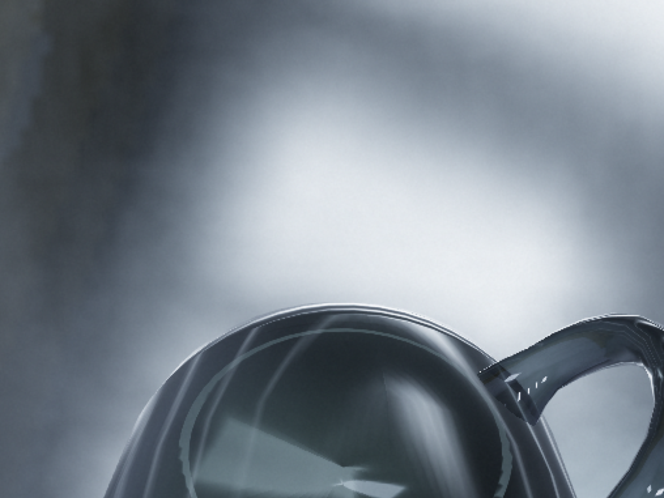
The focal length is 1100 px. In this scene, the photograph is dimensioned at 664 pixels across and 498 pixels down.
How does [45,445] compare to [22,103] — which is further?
[45,445]

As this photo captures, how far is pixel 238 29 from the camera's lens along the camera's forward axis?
0.347 feet

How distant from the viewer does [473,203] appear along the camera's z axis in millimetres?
114

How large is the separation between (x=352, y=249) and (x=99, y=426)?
1.48 inches

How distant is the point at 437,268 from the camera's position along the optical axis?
0.118 meters

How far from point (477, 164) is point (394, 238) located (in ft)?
0.040

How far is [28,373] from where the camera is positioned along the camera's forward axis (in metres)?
0.126

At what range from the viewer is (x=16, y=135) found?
0.112 metres

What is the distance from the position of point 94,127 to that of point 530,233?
0.046 metres

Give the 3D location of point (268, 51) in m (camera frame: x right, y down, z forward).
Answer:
(-0.006, -0.019, 0.107)

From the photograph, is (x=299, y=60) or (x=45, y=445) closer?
(x=299, y=60)

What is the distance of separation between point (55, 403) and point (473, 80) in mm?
61

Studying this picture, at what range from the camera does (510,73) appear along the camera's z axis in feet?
0.352

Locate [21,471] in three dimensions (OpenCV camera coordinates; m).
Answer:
(-0.037, 0.026, 0.132)

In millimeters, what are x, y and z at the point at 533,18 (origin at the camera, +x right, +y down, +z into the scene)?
(19, -22, 104)

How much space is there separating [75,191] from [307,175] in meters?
0.024

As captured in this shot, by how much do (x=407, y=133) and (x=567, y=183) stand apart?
0.058 feet

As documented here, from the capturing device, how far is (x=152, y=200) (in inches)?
4.52

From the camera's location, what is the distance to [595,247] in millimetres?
116

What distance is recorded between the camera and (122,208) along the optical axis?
11.5 centimetres
